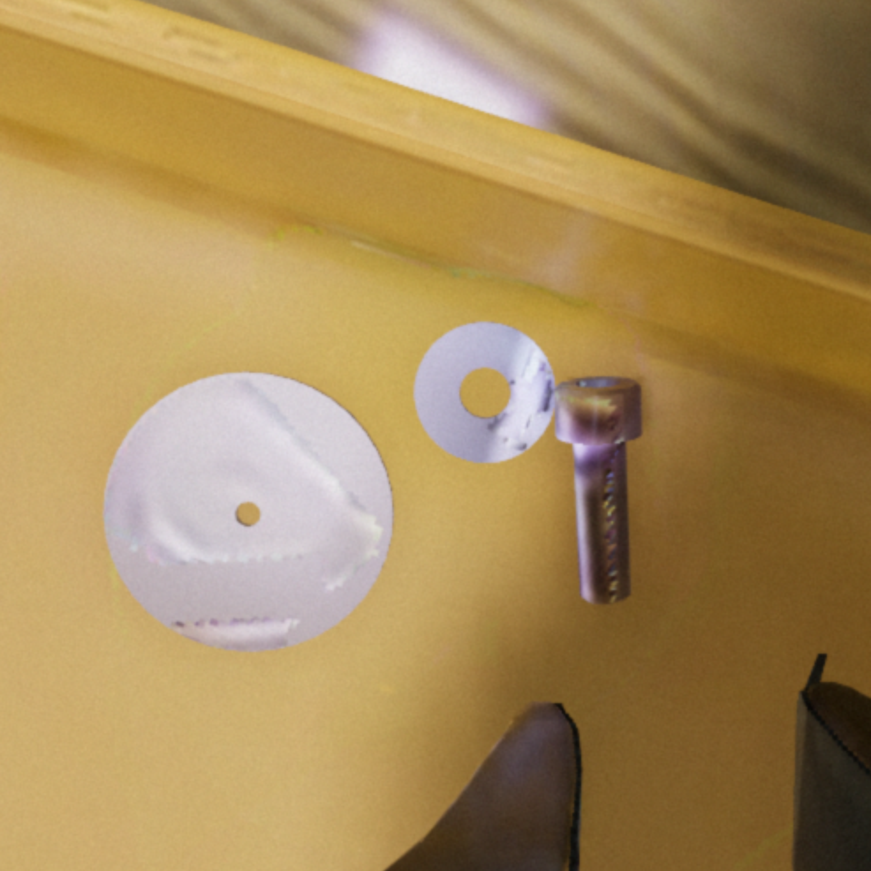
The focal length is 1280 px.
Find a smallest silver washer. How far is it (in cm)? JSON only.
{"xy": [449, 424], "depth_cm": 15.1}
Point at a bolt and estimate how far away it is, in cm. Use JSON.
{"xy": [601, 511], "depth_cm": 14.7}
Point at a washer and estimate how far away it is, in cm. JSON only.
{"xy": [221, 430], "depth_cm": 15.1}
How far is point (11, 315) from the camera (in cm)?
15.1
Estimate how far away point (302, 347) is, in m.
0.152
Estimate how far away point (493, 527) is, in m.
0.154
